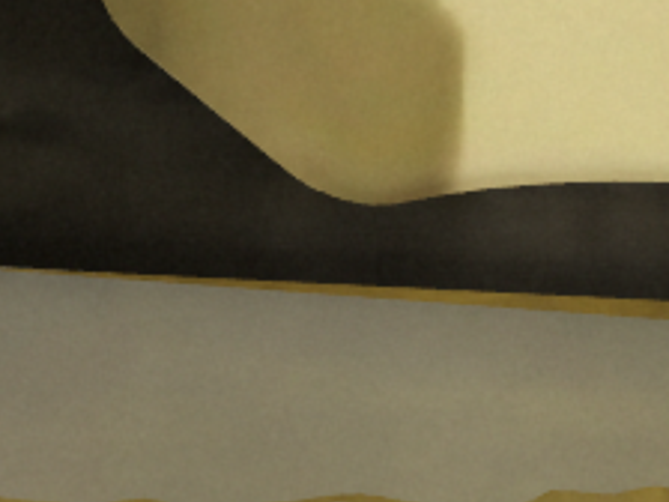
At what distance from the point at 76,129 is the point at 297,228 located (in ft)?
0.09

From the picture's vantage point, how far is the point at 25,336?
0.18m

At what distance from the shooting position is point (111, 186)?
19.4cm

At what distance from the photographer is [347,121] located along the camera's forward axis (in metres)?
0.16

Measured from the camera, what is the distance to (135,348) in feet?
0.59

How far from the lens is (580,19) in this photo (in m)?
0.15

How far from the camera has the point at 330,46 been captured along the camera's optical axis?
15.5cm

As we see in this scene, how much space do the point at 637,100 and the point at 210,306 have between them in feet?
0.19

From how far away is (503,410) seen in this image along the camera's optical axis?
0.566ft

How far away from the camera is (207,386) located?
0.17 meters

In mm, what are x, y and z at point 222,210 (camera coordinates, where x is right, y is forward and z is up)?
(-13, 195, 5)

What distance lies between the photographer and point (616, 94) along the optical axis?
154 millimetres

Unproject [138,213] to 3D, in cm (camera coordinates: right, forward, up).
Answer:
(-2.3, 19.6, 0.4)

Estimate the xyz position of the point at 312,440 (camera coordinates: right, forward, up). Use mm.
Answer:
(-2, 168, -19)
